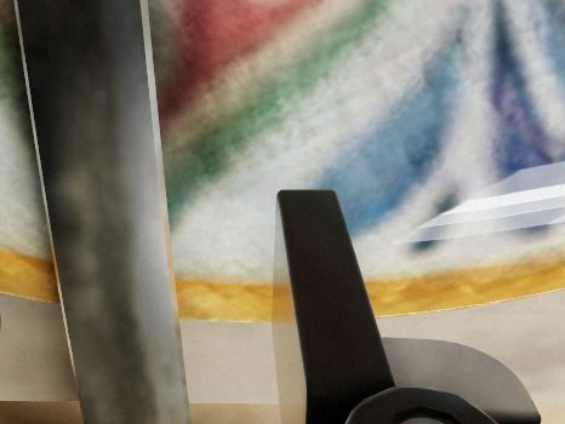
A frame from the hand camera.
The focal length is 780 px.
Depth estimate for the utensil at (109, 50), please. About 8.6 centimetres
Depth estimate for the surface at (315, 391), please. About 6.3 centimetres
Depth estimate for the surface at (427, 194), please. About 11.3 centimetres
